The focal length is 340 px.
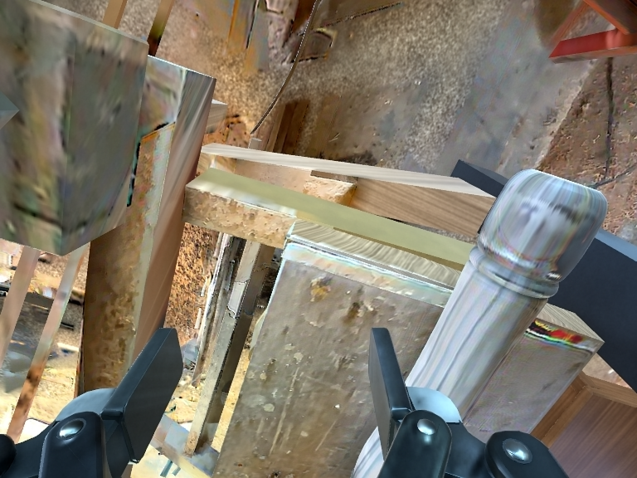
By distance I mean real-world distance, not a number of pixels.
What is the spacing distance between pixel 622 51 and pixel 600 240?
471mm

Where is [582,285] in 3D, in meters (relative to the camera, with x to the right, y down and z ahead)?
(0.359, 0.062, 0.462)

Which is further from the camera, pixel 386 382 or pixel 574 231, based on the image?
pixel 574 231

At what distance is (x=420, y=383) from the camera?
0.256m

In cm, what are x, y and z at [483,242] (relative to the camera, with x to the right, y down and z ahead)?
(10.6, 0.2, 21.8)

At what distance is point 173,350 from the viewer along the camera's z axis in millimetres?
122

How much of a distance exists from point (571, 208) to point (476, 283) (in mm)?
67

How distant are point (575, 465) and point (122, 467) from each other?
1061mm

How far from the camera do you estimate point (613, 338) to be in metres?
0.401

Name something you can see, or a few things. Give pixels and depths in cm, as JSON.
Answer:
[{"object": "turned wooden leg", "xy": [547, 244], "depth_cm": 19.0}]

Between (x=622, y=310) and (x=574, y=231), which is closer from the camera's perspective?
(x=574, y=231)

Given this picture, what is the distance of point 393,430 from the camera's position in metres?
0.090

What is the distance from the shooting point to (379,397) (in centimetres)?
10.5

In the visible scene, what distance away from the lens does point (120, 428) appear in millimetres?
91

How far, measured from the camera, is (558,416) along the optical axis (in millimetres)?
791

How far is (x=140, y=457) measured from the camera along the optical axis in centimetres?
9.8

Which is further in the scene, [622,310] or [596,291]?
[596,291]

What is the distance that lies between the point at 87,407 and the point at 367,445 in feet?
0.905
